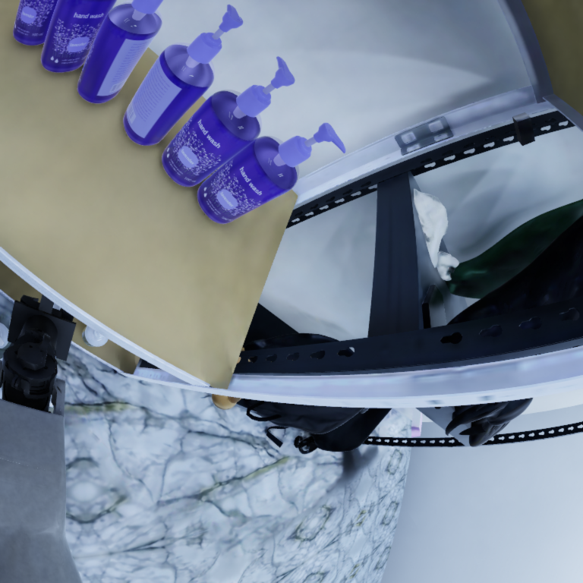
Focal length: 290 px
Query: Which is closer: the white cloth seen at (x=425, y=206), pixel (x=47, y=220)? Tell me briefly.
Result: Should be pixel (x=47, y=220).
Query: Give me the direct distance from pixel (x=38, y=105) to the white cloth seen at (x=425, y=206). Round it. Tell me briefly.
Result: Best guess: 54 cm.
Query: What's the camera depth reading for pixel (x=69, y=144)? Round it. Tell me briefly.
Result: Somewhere near 23 cm.
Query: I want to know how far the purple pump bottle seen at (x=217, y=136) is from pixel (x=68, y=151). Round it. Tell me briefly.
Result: 18 cm
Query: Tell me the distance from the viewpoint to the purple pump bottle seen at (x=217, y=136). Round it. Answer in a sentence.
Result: It's about 26 cm away.
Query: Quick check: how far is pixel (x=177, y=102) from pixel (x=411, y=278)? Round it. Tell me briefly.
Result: Just about 32 cm.
